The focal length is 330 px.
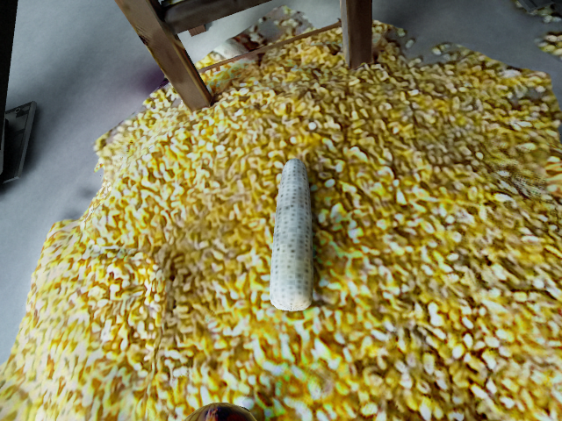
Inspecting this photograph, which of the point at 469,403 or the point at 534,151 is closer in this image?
the point at 469,403

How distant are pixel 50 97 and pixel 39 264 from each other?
34.1 centimetres

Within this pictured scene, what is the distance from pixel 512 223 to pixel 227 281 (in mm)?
251

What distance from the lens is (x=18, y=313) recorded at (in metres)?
0.41

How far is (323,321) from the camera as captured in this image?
0.847ft

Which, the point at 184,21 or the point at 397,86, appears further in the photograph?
the point at 397,86

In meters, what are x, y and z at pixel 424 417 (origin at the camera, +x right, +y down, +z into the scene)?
(0.097, 0.141, 0.224)

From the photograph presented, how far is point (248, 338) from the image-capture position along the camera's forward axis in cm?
27.7

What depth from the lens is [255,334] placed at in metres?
0.27

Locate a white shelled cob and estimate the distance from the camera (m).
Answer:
(291, 250), 0.254 m

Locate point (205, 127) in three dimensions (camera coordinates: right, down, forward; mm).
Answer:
(-93, -102, 405)

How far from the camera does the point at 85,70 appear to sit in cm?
60.2

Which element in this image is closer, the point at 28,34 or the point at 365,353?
the point at 365,353

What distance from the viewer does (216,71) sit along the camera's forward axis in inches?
20.02

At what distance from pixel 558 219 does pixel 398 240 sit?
0.451ft

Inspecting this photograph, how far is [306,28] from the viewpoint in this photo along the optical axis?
508 millimetres

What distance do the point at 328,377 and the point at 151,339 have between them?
185 mm

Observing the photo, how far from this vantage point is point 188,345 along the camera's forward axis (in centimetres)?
29.9
